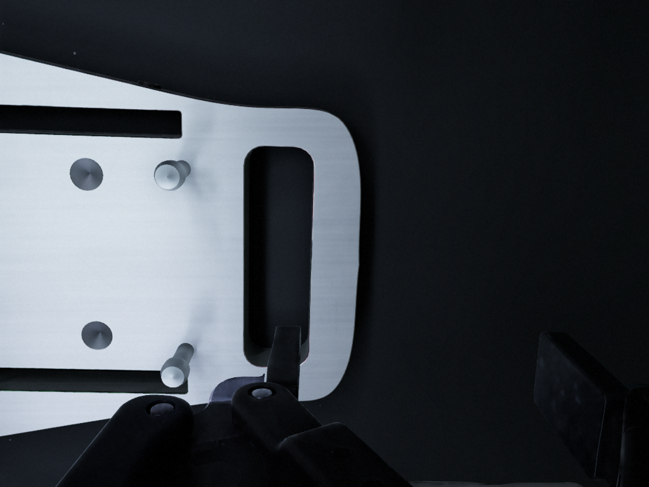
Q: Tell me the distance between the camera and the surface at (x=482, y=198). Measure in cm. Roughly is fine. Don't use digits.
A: Twenty-seven centimetres
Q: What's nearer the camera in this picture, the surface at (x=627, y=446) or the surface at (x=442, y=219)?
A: The surface at (x=627, y=446)
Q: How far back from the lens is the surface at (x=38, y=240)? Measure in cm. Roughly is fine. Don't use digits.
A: Twenty-four centimetres
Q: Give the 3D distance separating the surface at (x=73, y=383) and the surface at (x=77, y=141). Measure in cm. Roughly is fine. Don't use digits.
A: Eleven centimetres
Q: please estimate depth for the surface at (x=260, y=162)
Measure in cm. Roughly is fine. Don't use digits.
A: Twenty-six centimetres
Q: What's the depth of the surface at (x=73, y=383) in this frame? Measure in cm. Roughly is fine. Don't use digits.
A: Twenty-seven centimetres
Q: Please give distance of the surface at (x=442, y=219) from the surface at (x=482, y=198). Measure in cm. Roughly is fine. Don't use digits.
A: Two centimetres
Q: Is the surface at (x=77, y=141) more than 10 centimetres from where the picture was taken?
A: Yes
